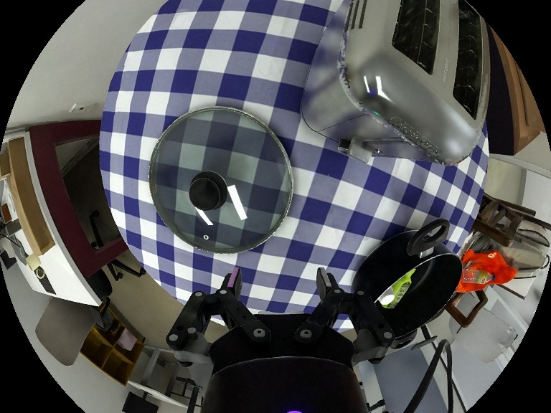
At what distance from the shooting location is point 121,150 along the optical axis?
0.899ft

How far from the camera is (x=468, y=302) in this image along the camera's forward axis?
0.732m

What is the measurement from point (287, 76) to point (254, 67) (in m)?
0.051

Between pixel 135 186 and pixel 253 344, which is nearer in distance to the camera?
pixel 253 344

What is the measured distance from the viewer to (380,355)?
8.2cm

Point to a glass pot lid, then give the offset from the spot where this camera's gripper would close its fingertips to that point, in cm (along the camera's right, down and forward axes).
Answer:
(233,175), offset (-6.2, -11.0, 7.0)

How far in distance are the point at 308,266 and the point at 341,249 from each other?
0.071m

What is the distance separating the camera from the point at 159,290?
1415mm

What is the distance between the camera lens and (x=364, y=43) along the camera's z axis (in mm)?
76

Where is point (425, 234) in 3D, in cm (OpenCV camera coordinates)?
(20.1, 3.7, 20.4)

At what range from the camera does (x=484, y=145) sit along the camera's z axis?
0.814ft

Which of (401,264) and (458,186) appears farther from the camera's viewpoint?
(458,186)

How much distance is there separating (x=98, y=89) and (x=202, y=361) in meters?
0.939

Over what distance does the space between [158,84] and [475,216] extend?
0.757 m

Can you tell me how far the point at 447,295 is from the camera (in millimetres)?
282

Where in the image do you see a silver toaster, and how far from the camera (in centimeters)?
(435, 62), 7.1 centimeters

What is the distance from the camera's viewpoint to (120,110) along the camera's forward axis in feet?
0.808

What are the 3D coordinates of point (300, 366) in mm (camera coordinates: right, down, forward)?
(9, 58, 53)
